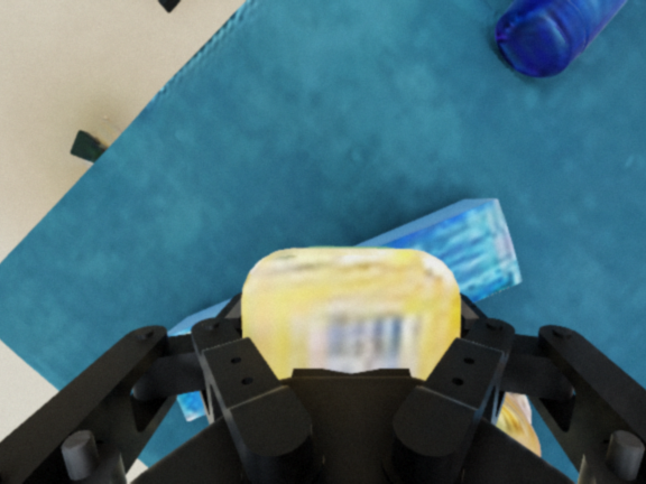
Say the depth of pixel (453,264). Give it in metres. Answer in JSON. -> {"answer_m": 0.188}
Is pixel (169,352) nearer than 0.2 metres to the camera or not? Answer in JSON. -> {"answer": true}
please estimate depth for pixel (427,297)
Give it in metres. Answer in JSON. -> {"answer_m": 0.106}
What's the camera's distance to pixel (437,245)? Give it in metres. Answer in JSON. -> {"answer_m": 0.187}
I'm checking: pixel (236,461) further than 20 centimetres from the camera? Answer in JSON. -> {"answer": false}
